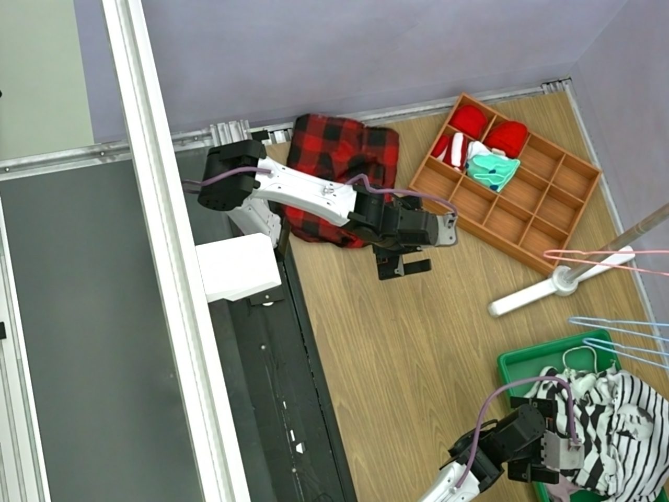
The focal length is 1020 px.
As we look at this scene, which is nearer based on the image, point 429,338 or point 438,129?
point 429,338

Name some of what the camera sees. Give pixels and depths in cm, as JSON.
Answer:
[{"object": "pink hanger", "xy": [655, 251], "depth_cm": 170.9}, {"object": "blue hanger", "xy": [598, 326], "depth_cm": 175.6}, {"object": "black-and-white garment", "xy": [588, 380], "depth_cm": 204.8}]

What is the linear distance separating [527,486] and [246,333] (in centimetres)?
62.3

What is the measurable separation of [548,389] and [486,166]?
18.44 inches

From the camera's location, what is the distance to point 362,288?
6.786ft

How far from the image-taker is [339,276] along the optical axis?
2.07 meters

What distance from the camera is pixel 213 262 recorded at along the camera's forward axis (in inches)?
39.18

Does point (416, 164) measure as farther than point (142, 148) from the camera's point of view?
Yes

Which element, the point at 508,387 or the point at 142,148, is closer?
the point at 142,148

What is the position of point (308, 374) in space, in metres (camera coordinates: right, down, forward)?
(-0.050, 0.240, 1.989)

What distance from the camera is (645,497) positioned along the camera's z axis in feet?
6.37

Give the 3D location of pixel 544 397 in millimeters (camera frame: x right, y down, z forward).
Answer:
(409, 284, 1993)

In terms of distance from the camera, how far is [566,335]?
2.11m

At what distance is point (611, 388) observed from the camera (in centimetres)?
200.6

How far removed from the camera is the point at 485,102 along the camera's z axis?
7.479ft

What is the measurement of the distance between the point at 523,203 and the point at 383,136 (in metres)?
0.33

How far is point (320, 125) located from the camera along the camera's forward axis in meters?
2.16

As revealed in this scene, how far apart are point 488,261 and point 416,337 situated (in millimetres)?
233
